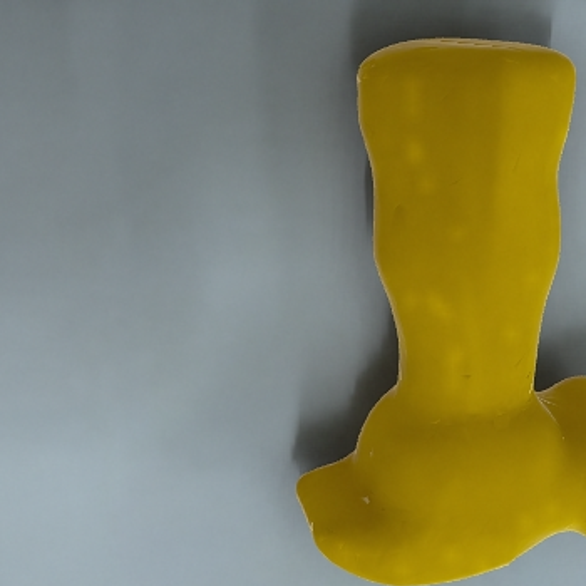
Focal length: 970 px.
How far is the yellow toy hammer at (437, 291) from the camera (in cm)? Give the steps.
True size ≈ 10.7 cm
Edge pixels: (386, 47), (496, 569)
Apparent size = √((496 − 386)² + (569 − 47)²) = 533 px
Depth = focal length × true size ÷ apparent size = 970 × 10.7 ÷ 533 = 19.5 cm
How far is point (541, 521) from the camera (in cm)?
20.2
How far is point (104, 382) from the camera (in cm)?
20.0
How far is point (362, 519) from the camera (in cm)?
19.7
